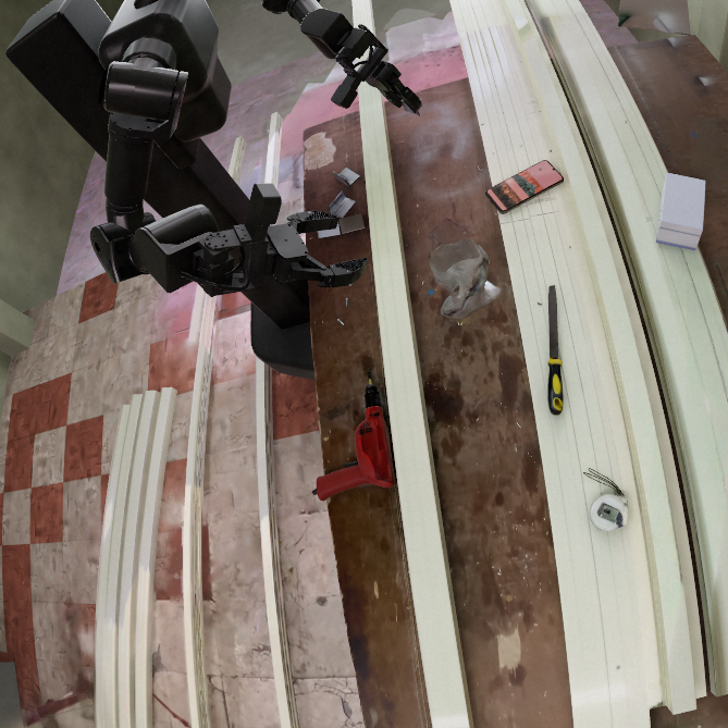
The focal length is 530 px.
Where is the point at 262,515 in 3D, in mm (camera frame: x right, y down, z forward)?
(-376, 548, 1857)

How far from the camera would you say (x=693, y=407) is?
2.577 ft

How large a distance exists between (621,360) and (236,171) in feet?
7.91

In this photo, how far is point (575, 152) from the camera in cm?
97.3

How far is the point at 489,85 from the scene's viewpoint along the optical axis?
120.9 centimetres

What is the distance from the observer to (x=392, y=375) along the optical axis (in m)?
1.01

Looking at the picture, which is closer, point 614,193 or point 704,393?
point 704,393

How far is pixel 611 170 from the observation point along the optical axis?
1003 mm

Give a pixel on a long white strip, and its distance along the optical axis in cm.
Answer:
(285, 687), 160.6 cm

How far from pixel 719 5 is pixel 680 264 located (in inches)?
52.93

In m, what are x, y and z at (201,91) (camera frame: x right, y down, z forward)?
(-0.334, -0.527, 0.917)

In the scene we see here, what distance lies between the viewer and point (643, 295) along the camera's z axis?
887 millimetres

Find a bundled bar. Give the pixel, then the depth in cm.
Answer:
(121, 419), 230.4 cm

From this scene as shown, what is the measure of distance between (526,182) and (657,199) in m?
0.29

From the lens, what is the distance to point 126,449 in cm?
222.6

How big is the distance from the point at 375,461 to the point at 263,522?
1.06m

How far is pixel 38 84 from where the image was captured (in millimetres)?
831

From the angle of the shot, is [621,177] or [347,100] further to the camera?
[347,100]

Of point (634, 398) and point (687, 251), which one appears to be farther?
point (687, 251)
